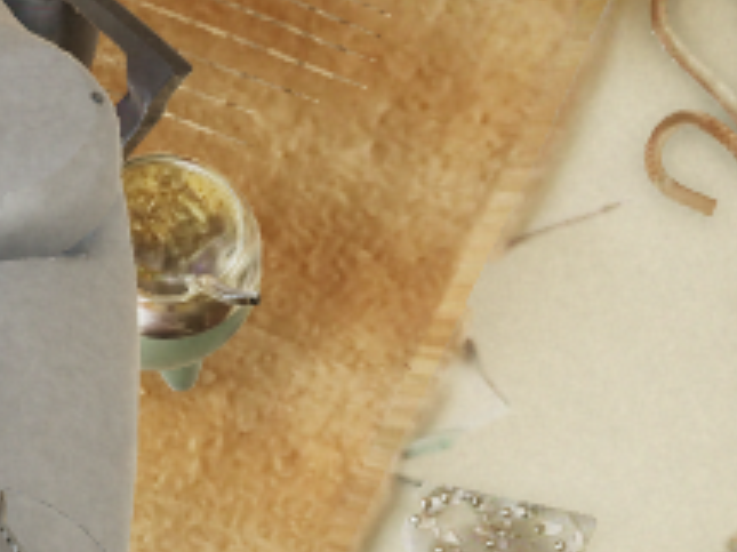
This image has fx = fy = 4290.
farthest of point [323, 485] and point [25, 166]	point [323, 485]
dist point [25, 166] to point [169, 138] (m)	0.5
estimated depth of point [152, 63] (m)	1.6
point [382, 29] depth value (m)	1.8
